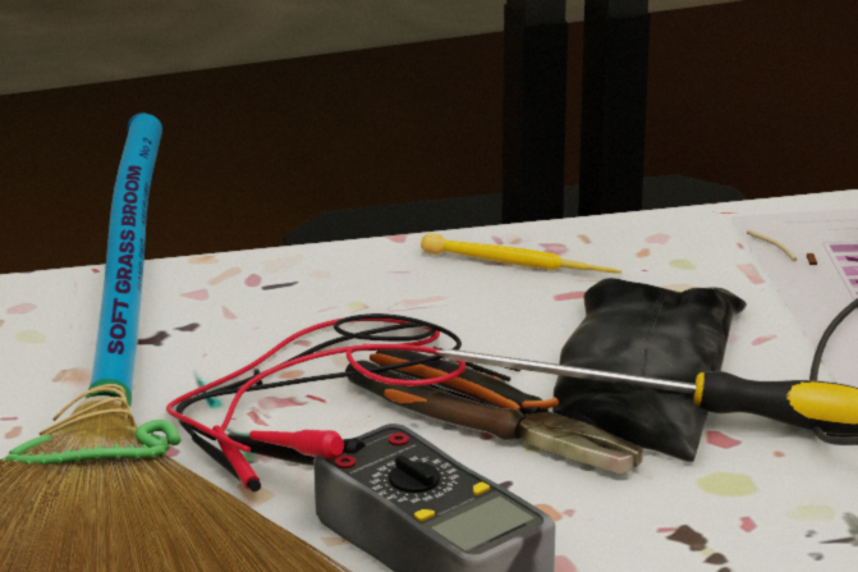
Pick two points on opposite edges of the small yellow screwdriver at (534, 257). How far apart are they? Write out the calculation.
Real size ~ 13.8 cm
Opposite edges: (420, 242), (621, 270)
Apparent size = sqrt((621 - 420)**2 + (270 - 242)**2) = 203 px
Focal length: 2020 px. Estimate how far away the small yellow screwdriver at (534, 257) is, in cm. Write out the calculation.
Depth = focal length * real size / apparent size = 2020 * 13.8 / 203 = 137.3 cm
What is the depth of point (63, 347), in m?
1.27
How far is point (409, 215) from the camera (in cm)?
260.6
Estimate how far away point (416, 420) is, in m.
1.18
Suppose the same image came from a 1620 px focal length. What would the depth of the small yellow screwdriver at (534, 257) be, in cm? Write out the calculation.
Depth = focal length * real size / apparent size = 1620 * 13.8 / 203 = 110.1 cm
